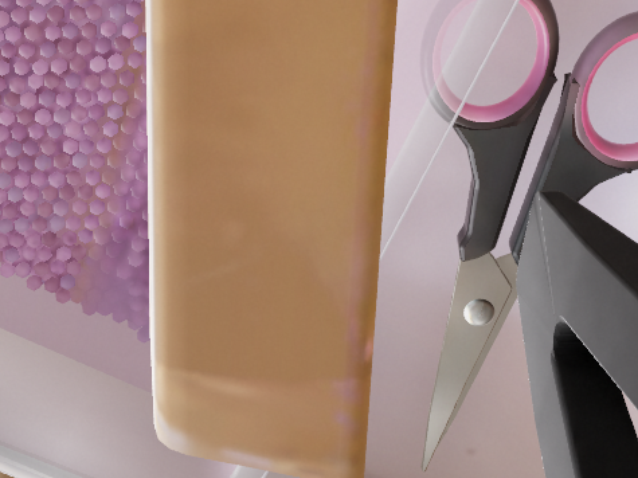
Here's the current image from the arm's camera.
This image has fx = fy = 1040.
point (238, 46) z distance from camera: 5.4 in
point (276, 32) z distance from camera: 5.4 in
point (364, 400) → point (285, 451) length: 0.6 in
point (623, 430) distance to camera: 4.2 in
